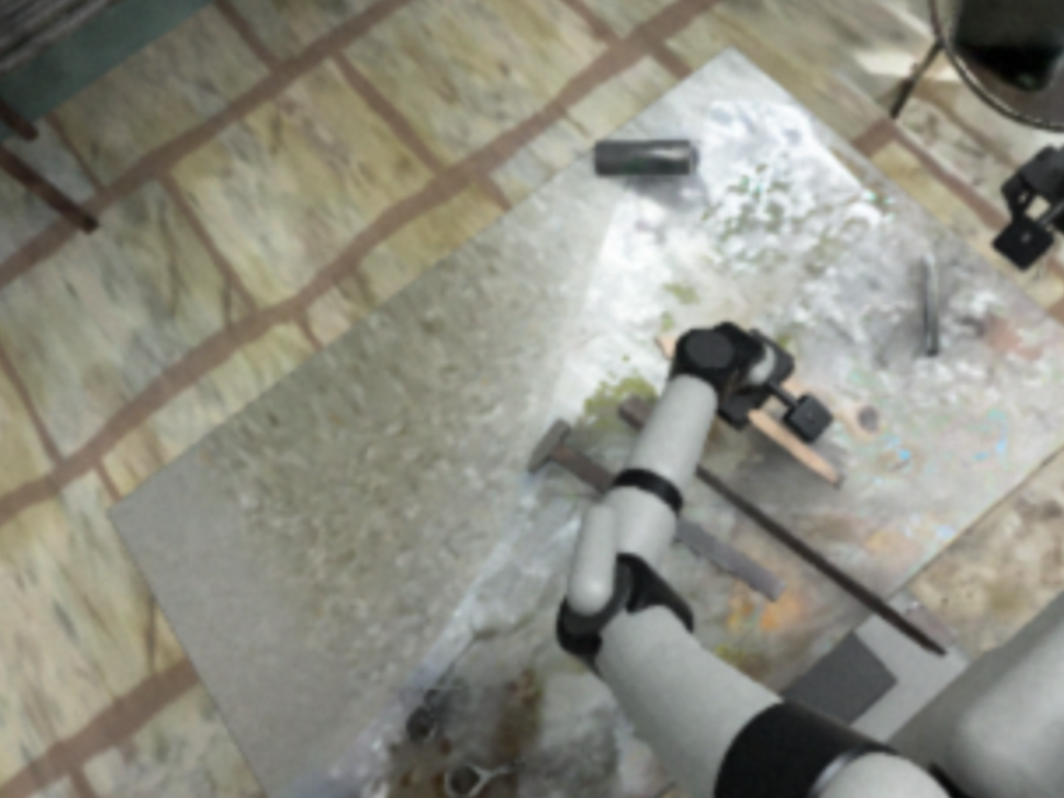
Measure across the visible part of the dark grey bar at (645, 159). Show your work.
Actual size ≈ 13.6 cm
Edge pixels: (591, 159), (688, 159)
Apparent size = 688 - 591 = 97 px
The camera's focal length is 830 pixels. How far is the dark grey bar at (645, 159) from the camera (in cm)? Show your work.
Depth = focal length · actual size / apparent size = 830 · 13.6 / 97 = 116.4 cm
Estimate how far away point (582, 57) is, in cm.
225.0
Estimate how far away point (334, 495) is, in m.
1.083
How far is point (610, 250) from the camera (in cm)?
115.1
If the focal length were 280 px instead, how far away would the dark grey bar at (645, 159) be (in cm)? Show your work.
Depth = focal length · actual size / apparent size = 280 · 13.6 / 97 = 39.3 cm
